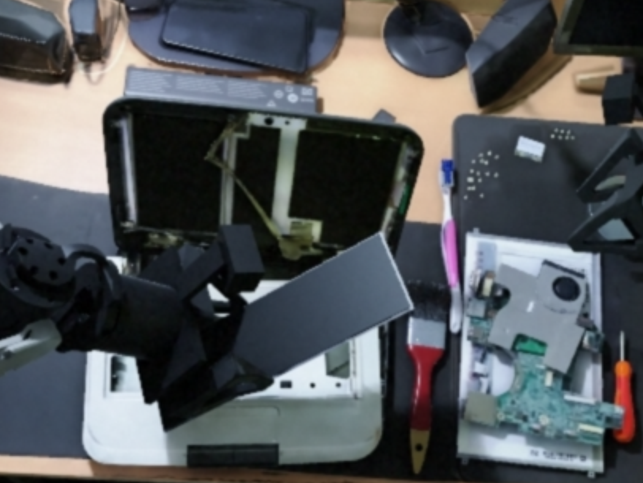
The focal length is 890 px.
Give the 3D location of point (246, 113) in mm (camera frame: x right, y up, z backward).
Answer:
(-61, 105, -736)

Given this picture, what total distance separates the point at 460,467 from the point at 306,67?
1.490 feet

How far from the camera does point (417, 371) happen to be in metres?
0.855

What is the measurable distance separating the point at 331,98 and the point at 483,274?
0.259m

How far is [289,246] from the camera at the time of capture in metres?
0.854

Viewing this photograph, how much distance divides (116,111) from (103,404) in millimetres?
261

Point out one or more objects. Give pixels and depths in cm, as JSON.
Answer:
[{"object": "green laptop motherboard", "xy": [540, 353], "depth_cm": 85.9}, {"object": "black computer speaker", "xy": [534, 15], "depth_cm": 96.5}]

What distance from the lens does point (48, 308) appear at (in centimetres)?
55.7

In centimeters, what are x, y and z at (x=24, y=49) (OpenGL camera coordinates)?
(-29.6, 19.1, -91.2)

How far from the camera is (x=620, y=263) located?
0.931m

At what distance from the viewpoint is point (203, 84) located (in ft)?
3.113

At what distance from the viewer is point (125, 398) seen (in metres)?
0.807

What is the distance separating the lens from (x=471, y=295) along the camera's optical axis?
896 millimetres

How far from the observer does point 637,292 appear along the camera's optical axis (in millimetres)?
919

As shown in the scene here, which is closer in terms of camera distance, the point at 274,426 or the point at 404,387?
the point at 274,426

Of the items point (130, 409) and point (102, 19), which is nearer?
point (130, 409)

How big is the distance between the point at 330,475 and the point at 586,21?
53.2 centimetres

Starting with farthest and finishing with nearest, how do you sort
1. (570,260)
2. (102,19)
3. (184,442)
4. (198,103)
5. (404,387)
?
(102,19) → (570,260) → (404,387) → (184,442) → (198,103)
